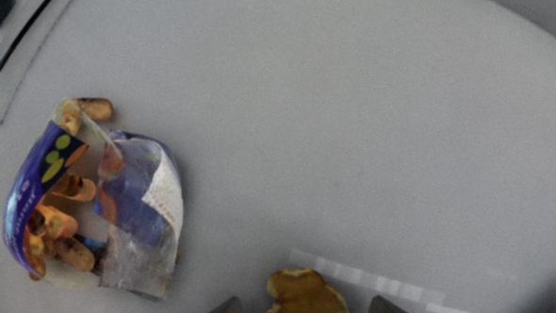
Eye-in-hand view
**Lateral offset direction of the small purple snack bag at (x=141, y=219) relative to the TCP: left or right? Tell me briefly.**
Left, no doubt.

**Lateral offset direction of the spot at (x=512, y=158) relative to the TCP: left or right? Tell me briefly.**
Right, no doubt.

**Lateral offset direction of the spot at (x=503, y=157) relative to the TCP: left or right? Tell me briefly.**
Right, no doubt.

